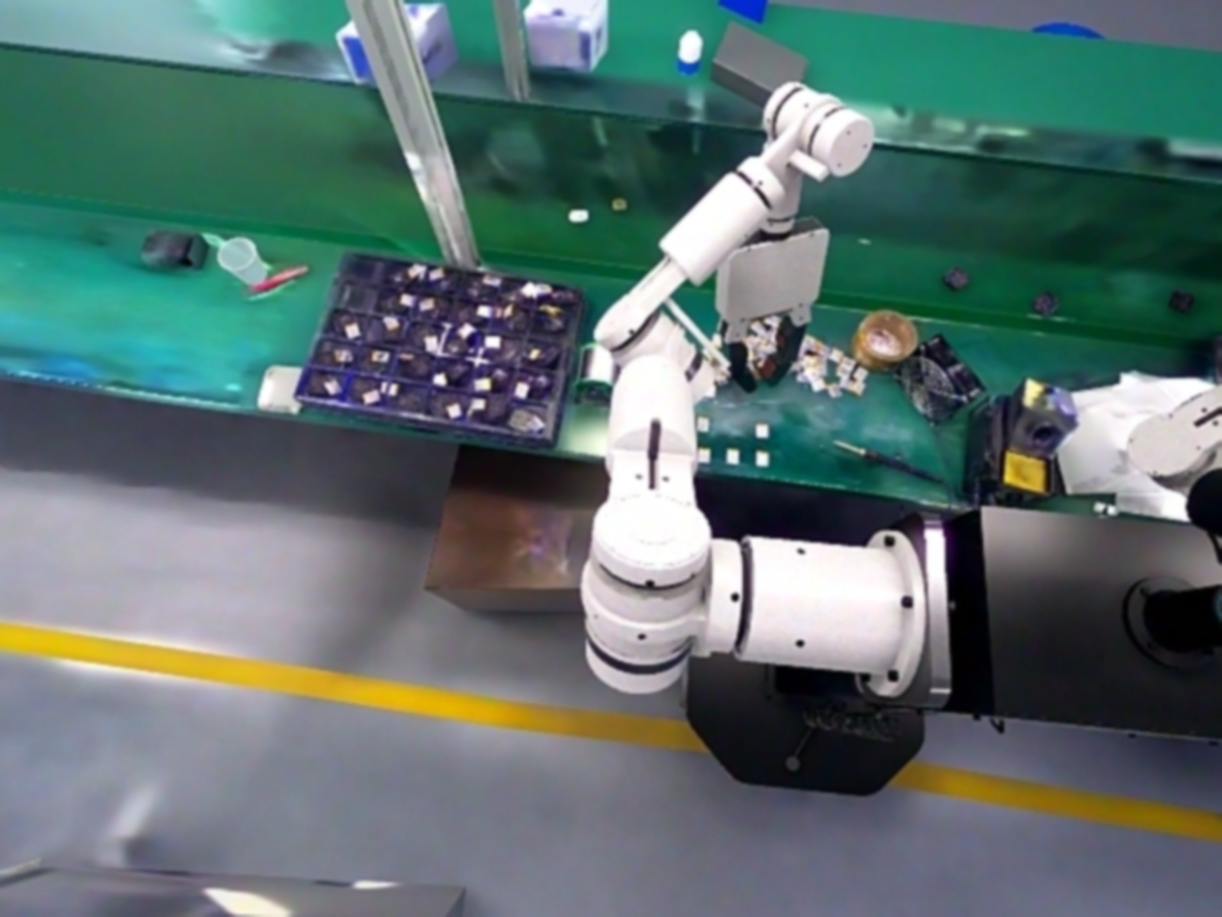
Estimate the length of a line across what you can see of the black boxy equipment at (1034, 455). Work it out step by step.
Actual size ≈ 17.6 cm
Edges: (1026, 494), (1050, 385)
Apparent size = √((1050 − 1026)² + (494 − 385)²) = 112 px
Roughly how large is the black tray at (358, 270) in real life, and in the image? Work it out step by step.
Actual size ≈ 45.1 cm
Edges: (317, 325), (572, 369)
Apparent size = √((572 − 317)² + (369 − 325)²) = 259 px
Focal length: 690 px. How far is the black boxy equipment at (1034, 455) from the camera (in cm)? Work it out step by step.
Distance from the camera = focal length × actual size / apparent size = 690 × 17.6 / 112 = 108.4 cm
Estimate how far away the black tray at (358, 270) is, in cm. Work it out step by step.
Distance from the camera = focal length × actual size / apparent size = 690 × 45.1 / 259 = 120.2 cm
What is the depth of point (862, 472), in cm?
117.2
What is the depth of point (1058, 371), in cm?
123.2
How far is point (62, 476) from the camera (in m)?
1.938
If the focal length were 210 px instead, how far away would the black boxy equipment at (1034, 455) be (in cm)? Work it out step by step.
Distance from the camera = focal length × actual size / apparent size = 210 × 17.6 / 112 = 33.0 cm
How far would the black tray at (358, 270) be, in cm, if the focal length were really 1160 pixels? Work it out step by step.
Distance from the camera = focal length × actual size / apparent size = 1160 × 45.1 / 259 = 202.0 cm
